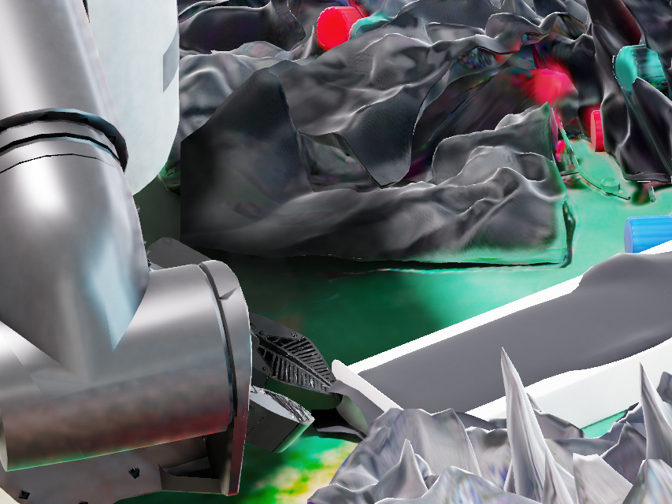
> Report the depth value at the point at 462,6.
Approximately 2.12 m.
> which one closer to camera, the point at 257,320 or the crumpled black bag seen at 298,187?
The point at 257,320.
> Where along the depth axis is the point at 320,416, counting from the camera?
Approximately 1.77 m.
> Tell me the distance between the camera and the point at 395,119.
Approximately 2.01 m.
> Camera-to-point at 69,497 range?
Approximately 1.17 m.
> Distance from camera: which is greater, the point at 50,70 or the point at 164,17?
The point at 164,17.
> Now find how far the crumpled black bag seen at 298,187 is from the point at 50,70.
Approximately 0.99 m.
